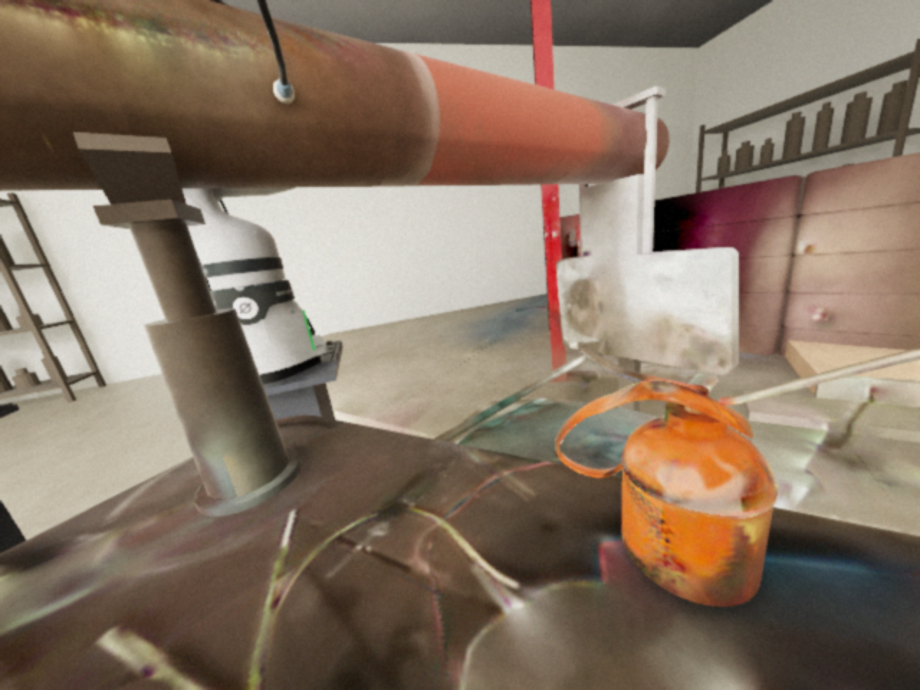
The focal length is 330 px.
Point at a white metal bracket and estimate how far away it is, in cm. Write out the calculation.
Position in the image: (684, 314)
Opposite edges: (647, 89), (647, 361)
Size in pixels = 361 − 89 = 272 px
Real size ≈ 51.4 cm
Distance = focal length × real size / size in pixels = 330 × 51.4 / 272 = 62.4 cm
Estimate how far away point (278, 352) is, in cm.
54.4
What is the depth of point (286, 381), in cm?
55.6
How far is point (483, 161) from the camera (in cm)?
41.5
